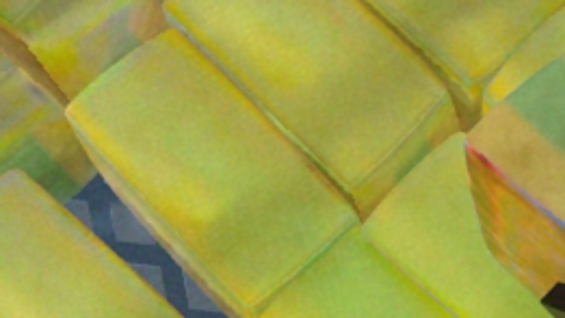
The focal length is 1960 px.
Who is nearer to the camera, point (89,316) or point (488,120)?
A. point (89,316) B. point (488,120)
B.
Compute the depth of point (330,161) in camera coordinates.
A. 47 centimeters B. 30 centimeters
A.
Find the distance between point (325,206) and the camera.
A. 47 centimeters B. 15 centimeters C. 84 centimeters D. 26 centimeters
A.
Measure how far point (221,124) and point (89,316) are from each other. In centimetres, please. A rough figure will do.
6 centimeters.
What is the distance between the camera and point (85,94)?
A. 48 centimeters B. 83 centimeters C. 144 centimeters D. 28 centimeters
A.
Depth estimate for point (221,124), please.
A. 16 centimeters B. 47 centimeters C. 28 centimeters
B.
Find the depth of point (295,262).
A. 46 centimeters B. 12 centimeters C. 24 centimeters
A.
